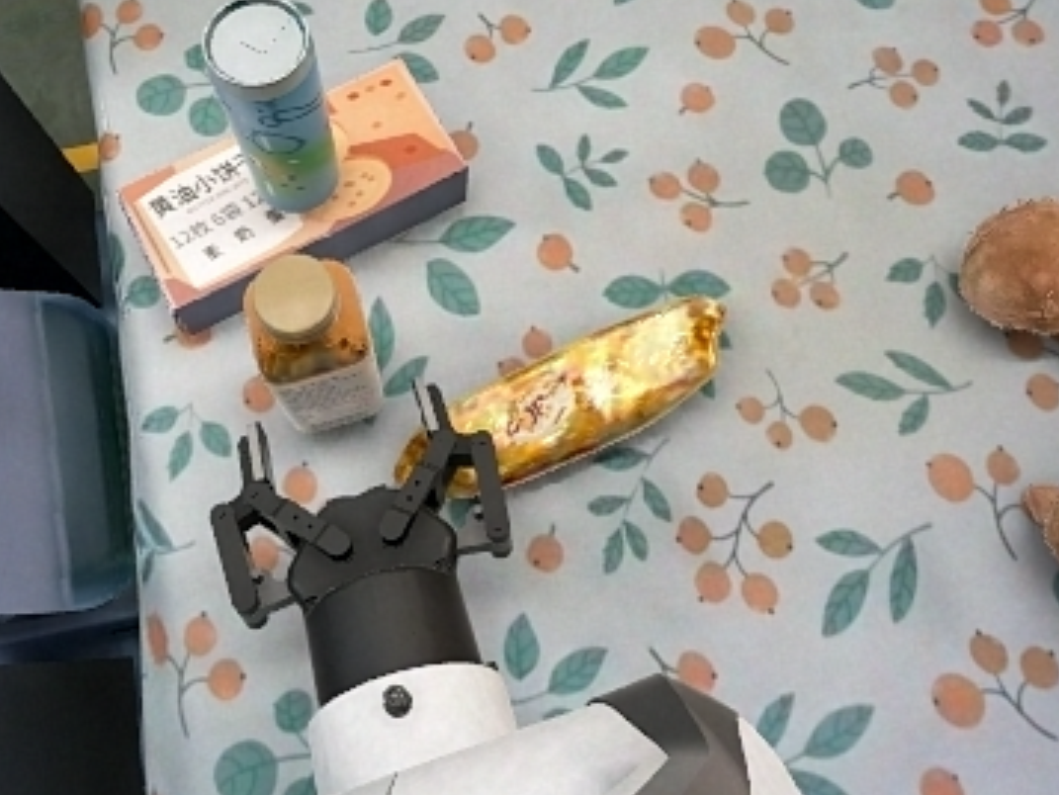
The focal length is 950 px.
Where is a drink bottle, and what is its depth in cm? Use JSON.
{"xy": [295, 372], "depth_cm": 46.2}
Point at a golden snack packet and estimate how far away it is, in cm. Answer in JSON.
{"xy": [579, 407], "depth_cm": 54.0}
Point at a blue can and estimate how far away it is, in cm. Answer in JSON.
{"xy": [283, 170], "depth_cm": 52.1}
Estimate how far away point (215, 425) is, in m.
0.586
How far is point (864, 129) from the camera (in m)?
0.643
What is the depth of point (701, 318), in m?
0.558
